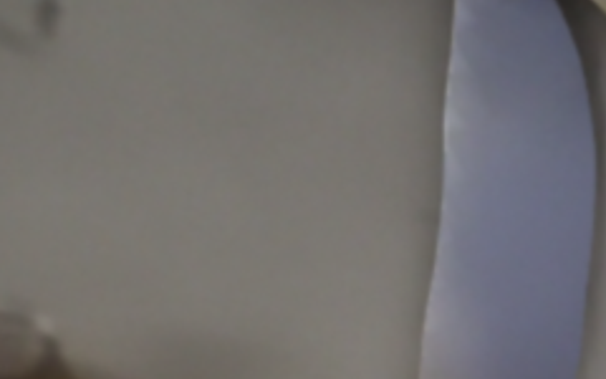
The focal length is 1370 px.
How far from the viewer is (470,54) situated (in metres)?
0.192

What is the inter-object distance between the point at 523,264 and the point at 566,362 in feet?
0.082

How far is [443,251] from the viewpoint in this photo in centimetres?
21.8

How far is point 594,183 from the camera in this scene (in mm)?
205

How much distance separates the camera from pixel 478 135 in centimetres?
20.1

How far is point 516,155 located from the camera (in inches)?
7.99

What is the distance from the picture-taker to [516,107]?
0.646 ft

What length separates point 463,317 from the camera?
0.747ft

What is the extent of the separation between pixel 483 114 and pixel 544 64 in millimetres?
12

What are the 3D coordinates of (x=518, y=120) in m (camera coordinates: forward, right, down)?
(0.198, 0.031, -0.010)

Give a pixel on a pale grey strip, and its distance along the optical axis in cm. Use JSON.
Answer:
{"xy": [486, 271], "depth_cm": 22.0}

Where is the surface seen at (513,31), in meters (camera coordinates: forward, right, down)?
(0.188, 0.029, -0.022)

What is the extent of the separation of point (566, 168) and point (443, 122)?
0.066ft

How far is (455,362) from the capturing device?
0.772ft
